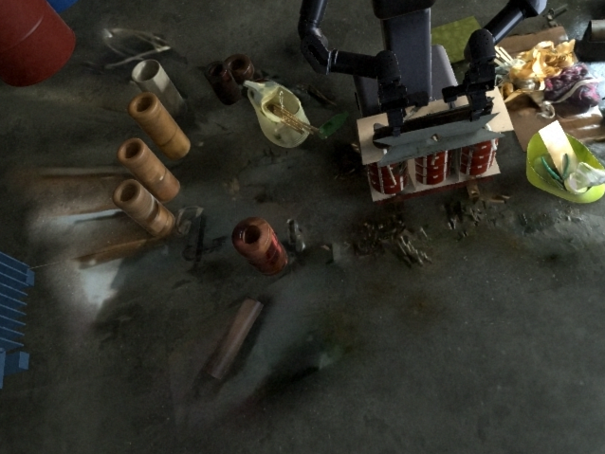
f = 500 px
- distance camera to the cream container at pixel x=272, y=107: 2.75m.
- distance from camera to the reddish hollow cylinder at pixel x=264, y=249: 2.13m.
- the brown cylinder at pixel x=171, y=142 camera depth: 2.69m.
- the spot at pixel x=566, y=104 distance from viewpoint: 2.39m.
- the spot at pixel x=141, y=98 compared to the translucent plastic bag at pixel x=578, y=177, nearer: The translucent plastic bag at pixel x=578, y=177.
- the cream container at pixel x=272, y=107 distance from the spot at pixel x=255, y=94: 0.25m.
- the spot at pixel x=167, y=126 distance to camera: 2.61m.
